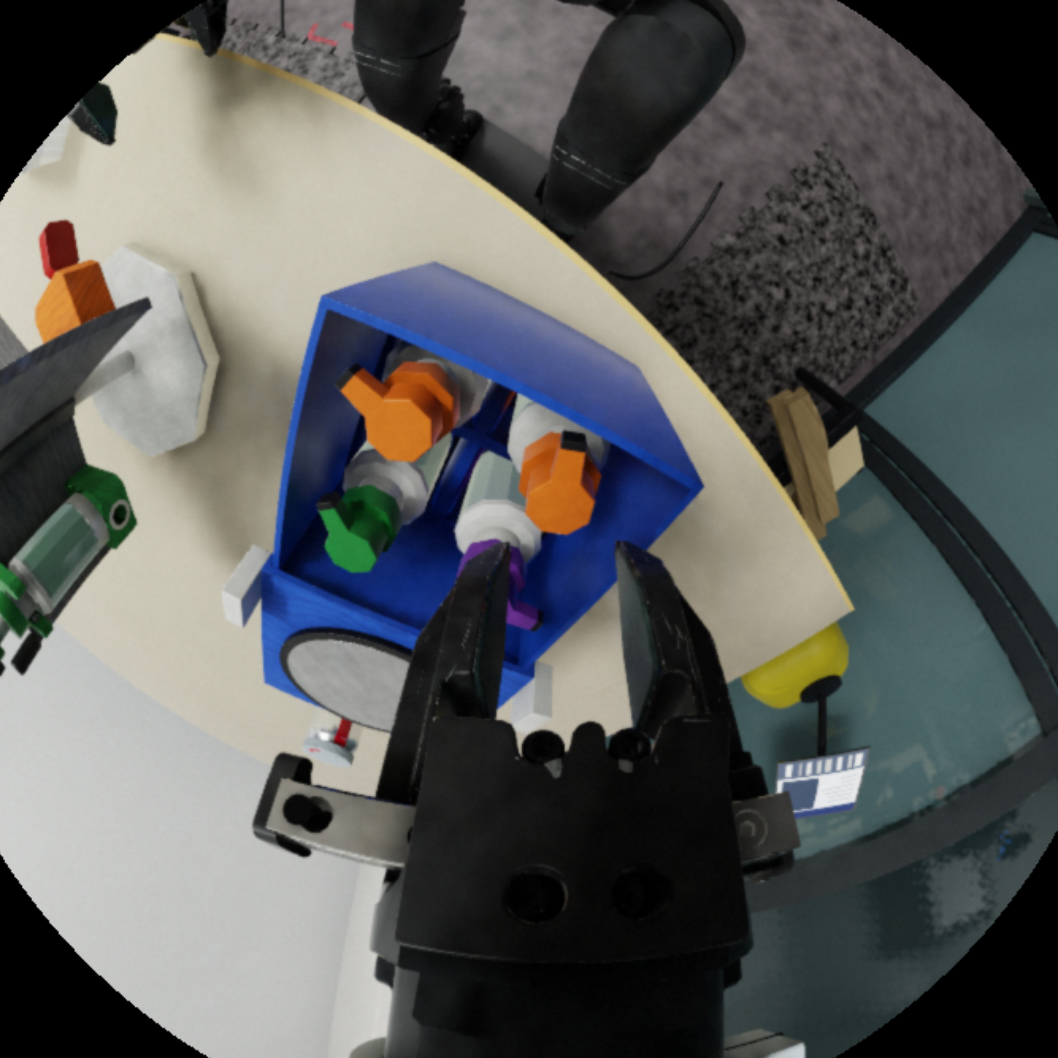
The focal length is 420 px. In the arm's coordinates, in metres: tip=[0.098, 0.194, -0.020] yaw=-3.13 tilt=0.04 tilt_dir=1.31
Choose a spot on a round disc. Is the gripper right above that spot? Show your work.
Round disc: at (345, 682)
Where the gripper would land: (562, 516)
Error right in the picture: about -0.108 m
Error up in the picture: about -0.096 m
Picture right, in the arm's axes = (cos(yaw), sin(yaw)) = (cos(-3.13), sin(-3.13)) = (-1.000, -0.012)
Picture up, in the arm's axes = (-sin(yaw), cos(yaw)) = (0.012, -1.000)
Move = error right * picture right + error up * picture up = -0.108 * (-1.000, -0.012) + (-0.096) * (0.012, -1.000) = (0.107, 0.097) m
Target = tip + move = (0.098, 0.194) + (0.107, 0.097) = (0.205, 0.291) m
Distance to move = sqrt(0.107^2 + 0.097^2) = 0.144 m
Lined up (within 0.02 m)? 0.144 >= 0.02, so no
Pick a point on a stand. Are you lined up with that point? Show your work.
Stand: at (167, 346)
Where the gripper would land: (562, 516)
Error right in the picture: about -0.245 m
Error up in the picture: about 0.069 m
Picture right, in the arm's axes = (cos(yaw), sin(yaw)) = (cos(-3.13), sin(-3.13)) = (-1.000, -0.012)
Picture up, in the arm's axes = (-sin(yaw), cos(yaw)) = (0.012, -1.000)
Move = error right * picture right + error up * picture up = -0.245 * (-1.000, -0.012) + 0.069 * (0.012, -1.000) = (0.246, -0.066) m
Target = tip + move = (0.098, 0.194) + (0.246, -0.066) = (0.344, 0.128) m
Distance to move = sqrt(0.246^2 + (-0.066)^2) = 0.255 m
Lined up (within 0.02 m)? 0.255 >= 0.02, so no
